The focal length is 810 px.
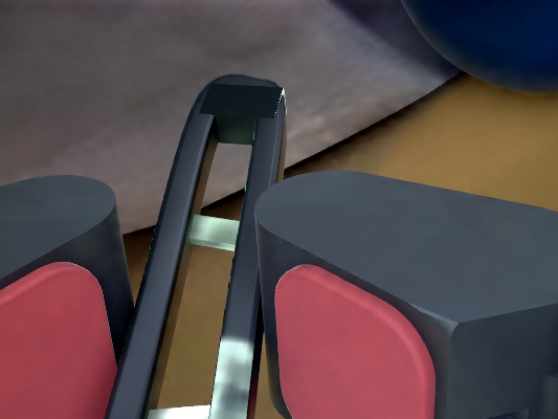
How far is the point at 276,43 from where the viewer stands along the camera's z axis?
0.35m

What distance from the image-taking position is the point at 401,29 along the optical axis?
34.6 cm

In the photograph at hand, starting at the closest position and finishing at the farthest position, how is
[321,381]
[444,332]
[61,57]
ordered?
[444,332] < [321,381] < [61,57]

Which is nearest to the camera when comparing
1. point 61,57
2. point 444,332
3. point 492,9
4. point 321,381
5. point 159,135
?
point 444,332

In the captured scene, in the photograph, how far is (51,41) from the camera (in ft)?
1.16

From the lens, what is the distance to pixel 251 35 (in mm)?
350

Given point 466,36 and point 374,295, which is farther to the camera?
point 466,36

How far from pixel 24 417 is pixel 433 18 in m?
0.23

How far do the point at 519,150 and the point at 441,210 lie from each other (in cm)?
20.1

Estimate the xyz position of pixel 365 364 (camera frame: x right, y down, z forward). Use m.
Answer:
(0.012, 0.022, 0.113)

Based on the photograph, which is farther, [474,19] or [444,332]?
[474,19]

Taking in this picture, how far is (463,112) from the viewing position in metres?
0.33

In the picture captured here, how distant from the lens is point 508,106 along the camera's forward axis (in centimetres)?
32.6

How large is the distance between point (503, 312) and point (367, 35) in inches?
10.19

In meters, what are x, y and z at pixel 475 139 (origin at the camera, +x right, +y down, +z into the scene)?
(0.078, -0.028, 0.318)

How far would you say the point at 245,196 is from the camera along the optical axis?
0.512 ft

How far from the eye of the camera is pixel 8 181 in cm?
30.7

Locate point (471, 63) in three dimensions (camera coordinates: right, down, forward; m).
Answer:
(0.074, -0.056, 0.308)

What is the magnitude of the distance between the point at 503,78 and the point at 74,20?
188mm

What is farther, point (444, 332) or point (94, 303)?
point (94, 303)

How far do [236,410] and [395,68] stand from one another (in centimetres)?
23.2

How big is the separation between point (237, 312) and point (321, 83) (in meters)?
0.21

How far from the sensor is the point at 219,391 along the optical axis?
127mm
